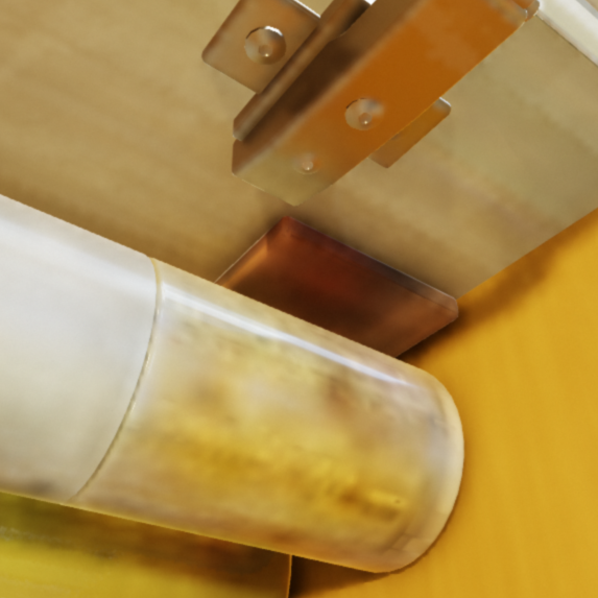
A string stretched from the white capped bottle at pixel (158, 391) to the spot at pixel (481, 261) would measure 9.8 cm.
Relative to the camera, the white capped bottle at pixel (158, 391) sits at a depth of 13.5 cm.
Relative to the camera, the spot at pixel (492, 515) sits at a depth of 16.8 cm.
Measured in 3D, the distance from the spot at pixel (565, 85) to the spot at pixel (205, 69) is 7.4 cm.
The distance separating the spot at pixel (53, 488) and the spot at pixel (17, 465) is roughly 1.0 cm.
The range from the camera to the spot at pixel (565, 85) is 14.5 cm.
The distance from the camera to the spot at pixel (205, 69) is 14.0 cm.
